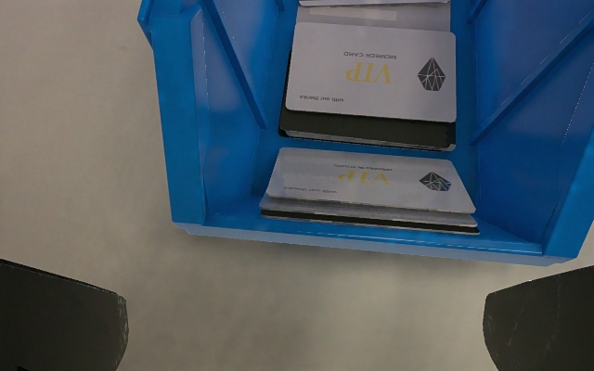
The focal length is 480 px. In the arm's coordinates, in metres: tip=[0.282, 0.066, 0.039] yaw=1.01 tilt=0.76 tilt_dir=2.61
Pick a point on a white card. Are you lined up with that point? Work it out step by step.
White card: at (295, 170)
Where the gripper would land if lowered straight down: (306, 321)
Error right in the image ≈ -0.005 m
Error up in the image ≈ 0.066 m
Image right, in the arm's axes = (cos(yaw), sin(yaw)) = (cos(1.01), sin(1.01)) = (0.532, 0.847)
Image up, in the arm's axes = (-sin(yaw), cos(yaw)) = (-0.847, 0.532)
Move = error right × image right + error up × image up = -0.005 × (0.532, 0.847) + 0.066 × (-0.847, 0.532) = (-0.059, 0.031) m
Target = tip + move = (0.282, 0.066) + (-0.059, 0.031) = (0.223, 0.097) m
Distance to move = √((-0.059)² + 0.031²) = 0.067 m
Lined up (within 0.02 m)? 0.067 ≥ 0.02, so no
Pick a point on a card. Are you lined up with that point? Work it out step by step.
Card: at (362, 88)
Where the gripper would land if lowered straight down: (306, 321)
Error right in the image ≈ 0.029 m
Error up in the image ≈ 0.114 m
Image right, in the arm's axes = (cos(yaw), sin(yaw)) = (cos(1.01), sin(1.01)) = (0.532, 0.847)
Image up, in the arm's axes = (-sin(yaw), cos(yaw)) = (-0.847, 0.532)
Move = error right × image right + error up × image up = 0.029 × (0.532, 0.847) + 0.114 × (-0.847, 0.532) = (-0.081, 0.085) m
Target = tip + move = (0.282, 0.066) + (-0.081, 0.085) = (0.201, 0.151) m
Distance to move = √((-0.081)² + 0.085²) = 0.117 m
Lined up (within 0.02 m)? 0.117 ≥ 0.02, so no
